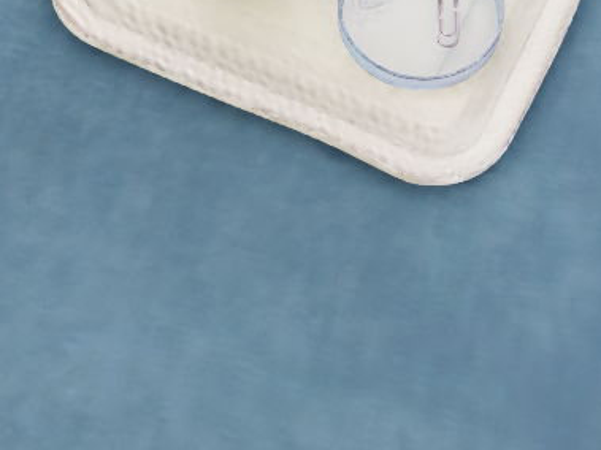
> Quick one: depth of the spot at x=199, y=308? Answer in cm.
48.1
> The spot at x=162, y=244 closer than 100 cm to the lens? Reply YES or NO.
YES
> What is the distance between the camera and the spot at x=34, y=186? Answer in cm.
49.8
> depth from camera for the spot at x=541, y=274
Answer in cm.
48.4
